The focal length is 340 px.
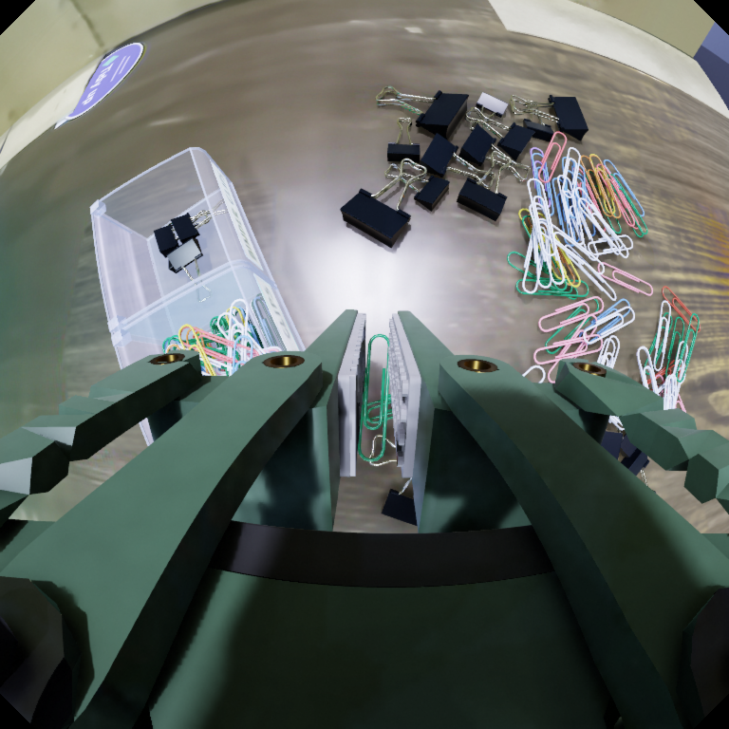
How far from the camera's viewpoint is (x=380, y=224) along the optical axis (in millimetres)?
163

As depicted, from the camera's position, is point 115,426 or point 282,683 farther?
point 115,426

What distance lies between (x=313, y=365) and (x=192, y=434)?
0.070 feet

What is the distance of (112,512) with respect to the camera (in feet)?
0.05

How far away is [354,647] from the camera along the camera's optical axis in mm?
14

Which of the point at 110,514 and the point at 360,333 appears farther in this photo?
the point at 360,333

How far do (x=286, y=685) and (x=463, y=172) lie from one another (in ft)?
0.69

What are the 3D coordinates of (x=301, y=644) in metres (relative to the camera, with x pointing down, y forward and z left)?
(0.015, 0.014, 0.003)

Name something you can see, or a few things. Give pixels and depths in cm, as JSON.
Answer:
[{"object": "green paper clip", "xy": [383, 382], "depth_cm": 12.4}, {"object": "binder clip", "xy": [438, 164], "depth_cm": 16.7}]

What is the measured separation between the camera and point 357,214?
0.536 ft

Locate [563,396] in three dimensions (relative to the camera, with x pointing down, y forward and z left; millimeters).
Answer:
(5, 47, -31)

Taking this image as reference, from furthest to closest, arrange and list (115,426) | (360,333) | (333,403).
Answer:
(360,333) > (333,403) > (115,426)

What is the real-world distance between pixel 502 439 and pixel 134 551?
0.03 m

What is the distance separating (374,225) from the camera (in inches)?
6.38

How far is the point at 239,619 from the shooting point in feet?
0.05

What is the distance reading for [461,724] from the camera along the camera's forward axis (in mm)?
9

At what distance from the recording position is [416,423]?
0.197 feet

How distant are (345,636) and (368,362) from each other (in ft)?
0.37
